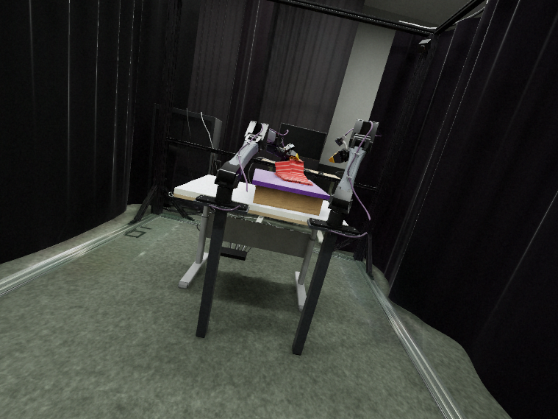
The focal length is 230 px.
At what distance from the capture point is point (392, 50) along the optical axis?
199.0 cm

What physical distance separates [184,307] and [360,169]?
74.27 inches

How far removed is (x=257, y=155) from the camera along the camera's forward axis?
10.514 ft

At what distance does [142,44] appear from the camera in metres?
2.046

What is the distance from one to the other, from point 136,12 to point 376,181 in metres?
2.486

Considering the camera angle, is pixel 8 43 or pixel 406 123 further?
pixel 406 123

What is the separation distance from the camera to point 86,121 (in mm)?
1510

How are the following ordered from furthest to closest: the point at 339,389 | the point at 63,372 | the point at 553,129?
the point at 553,129 → the point at 339,389 → the point at 63,372

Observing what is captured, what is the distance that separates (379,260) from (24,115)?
8.759 ft

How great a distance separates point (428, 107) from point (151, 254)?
8.179 ft

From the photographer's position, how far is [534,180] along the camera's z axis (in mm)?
1172

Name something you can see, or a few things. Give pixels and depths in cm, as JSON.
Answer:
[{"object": "shirt", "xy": [287, 175], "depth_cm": 126.6}, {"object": "board", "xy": [291, 199], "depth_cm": 106.9}]

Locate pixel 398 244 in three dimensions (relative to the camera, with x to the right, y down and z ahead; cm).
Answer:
(102.4, 29.4, 197.8)

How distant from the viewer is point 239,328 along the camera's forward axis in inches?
46.28

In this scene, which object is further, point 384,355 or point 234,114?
point 234,114

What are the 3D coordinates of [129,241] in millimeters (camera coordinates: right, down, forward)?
(-1118, 240, 1723)

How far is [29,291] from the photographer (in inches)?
43.51

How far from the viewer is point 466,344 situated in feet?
4.529
